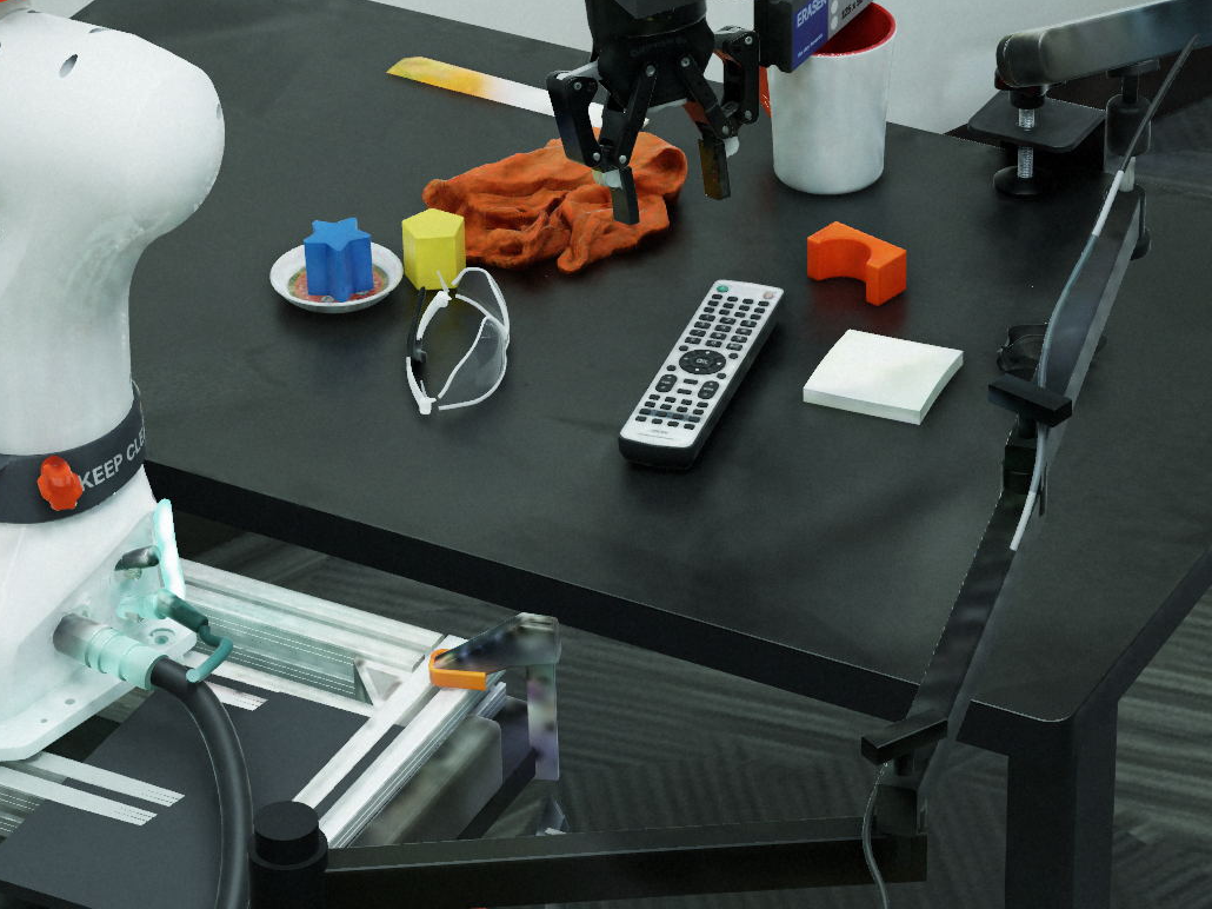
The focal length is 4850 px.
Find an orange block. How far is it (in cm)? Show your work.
Pixel: (846, 260)
Edges: (807, 243), (905, 284)
Size in pixels = sqrt((905 - 807)**2 + (284 - 243)**2) = 106 px
Actual size ~ 6.9 cm
Distance = focal length * actual size / size in pixels = 4850 * 6.9 / 106 = 315.7 cm
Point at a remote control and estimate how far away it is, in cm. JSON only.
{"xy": [674, 391], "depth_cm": 300.5}
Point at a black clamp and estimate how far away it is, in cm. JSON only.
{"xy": [1003, 118], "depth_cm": 324.3}
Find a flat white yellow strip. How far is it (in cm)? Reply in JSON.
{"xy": [538, 101], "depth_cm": 337.3}
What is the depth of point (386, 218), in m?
3.25
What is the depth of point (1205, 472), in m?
2.94
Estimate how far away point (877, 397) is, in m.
3.01
